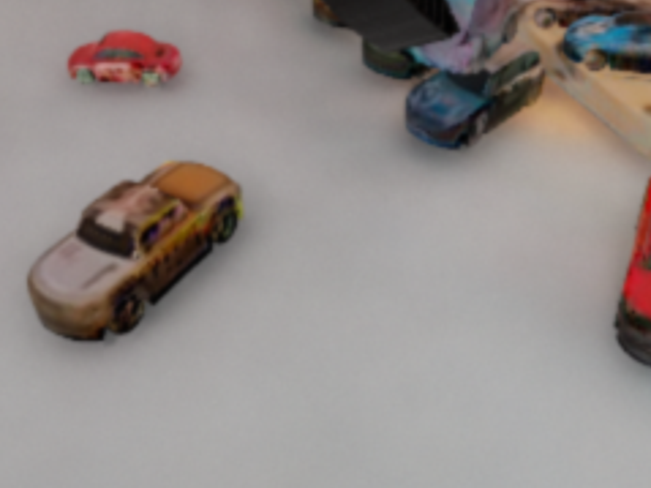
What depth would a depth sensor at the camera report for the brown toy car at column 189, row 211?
about 22.6cm
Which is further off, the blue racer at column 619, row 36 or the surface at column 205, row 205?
the blue racer at column 619, row 36
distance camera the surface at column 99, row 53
about 30.8cm
